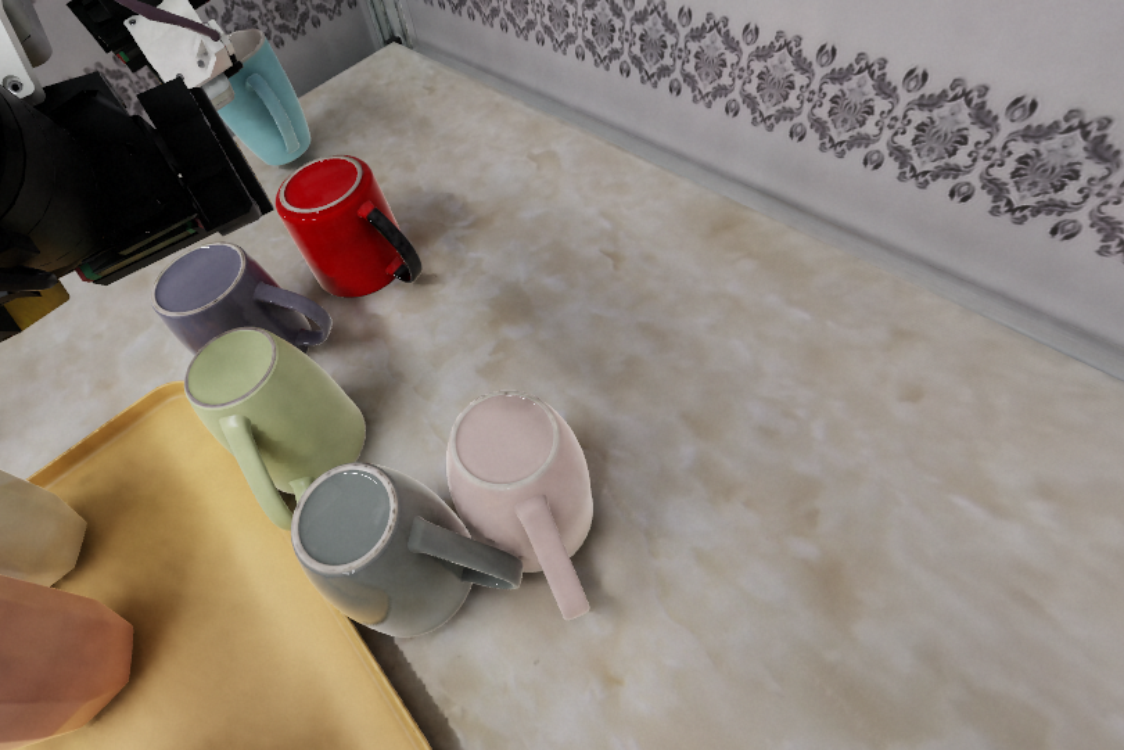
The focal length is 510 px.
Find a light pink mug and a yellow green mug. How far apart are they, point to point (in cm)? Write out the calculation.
Light pink mug: pixel (495, 481), depth ~ 23.0 cm
Yellow green mug: pixel (313, 423), depth ~ 31.5 cm
Difference in the image plane ~ 11.5 cm
Depth difference = 31.5 - 23.0 = 8.5 cm
Straight-line distance = sqrt(difference in the image plane**2 + depth difference**2) = sqrt(11.5**2 + 8.5**2) = 14.3 cm
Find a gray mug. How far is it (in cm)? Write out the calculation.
Pixel: (391, 566)
Opposite edges: (349, 618), (441, 500)
Span in the image = sqrt((441 - 349)**2 + (618 - 500)**2) = 150 px
Real span ~ 7.3 cm
Distance from the camera = focal length * real span / span in the image = 510 * 7.3 / 150 = 24.8 cm
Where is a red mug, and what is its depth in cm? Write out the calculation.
Pixel: (338, 192)
Opposite edges: (302, 253), (389, 206)
Span in the image = sqrt((389 - 302)**2 + (253 - 206)**2) = 99 px
Real span ~ 8.2 cm
Distance from the camera = focal length * real span / span in the image = 510 * 8.2 / 99 = 42.2 cm
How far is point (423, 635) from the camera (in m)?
0.30
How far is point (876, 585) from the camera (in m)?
0.27
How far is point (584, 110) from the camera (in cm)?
56.3
